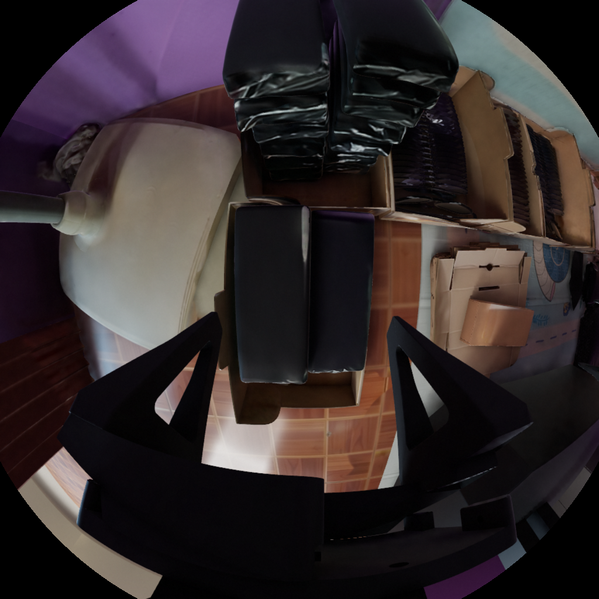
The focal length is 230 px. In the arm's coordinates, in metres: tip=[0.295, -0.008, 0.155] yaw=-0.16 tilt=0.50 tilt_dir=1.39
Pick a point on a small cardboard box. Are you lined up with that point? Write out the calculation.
Small cardboard box: pixel (495, 323)
Going straight down, the gripper lands at: (304, 291)
Error right in the picture ≈ 0.299 m
Error up in the picture ≈ -0.047 m
Picture right, in the arm's axes = (cos(yaw), sin(yaw)) = (cos(-0.16), sin(-0.16)) = (0.987, -0.159)
Picture up, in the arm's axes = (-sin(yaw), cos(yaw)) = (0.159, 0.987)
Move = error right · picture right + error up · picture up = 0.299 · (0.987, -0.159) + (-0.047) · (0.159, 0.987) = (0.288, -0.094) m
New position = tip + move = (0.295, -0.008) + (0.288, -0.094) = (0.583, -0.102) m
Length of the move = √(0.288² + (-0.094)²) = 0.303 m
Lined up (within 0.02 m)? 0.303 ≥ 0.02, so no
